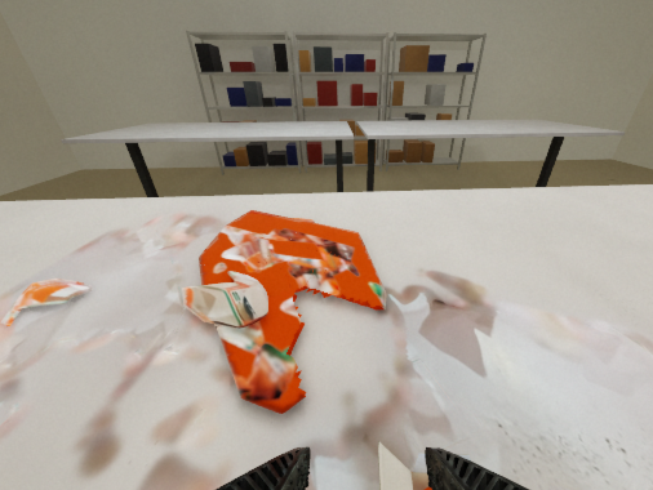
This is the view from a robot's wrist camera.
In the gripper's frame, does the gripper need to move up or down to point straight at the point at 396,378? down
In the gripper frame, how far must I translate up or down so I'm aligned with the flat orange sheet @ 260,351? 3.7 cm down
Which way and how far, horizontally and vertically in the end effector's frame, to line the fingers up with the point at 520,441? 15.4 cm right / 9.8 cm down
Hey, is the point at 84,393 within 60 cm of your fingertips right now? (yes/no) yes
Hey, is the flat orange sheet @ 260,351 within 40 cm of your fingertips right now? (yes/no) yes
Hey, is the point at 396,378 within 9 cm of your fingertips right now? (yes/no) no
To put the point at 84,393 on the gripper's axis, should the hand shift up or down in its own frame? down
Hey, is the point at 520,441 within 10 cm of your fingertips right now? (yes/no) no
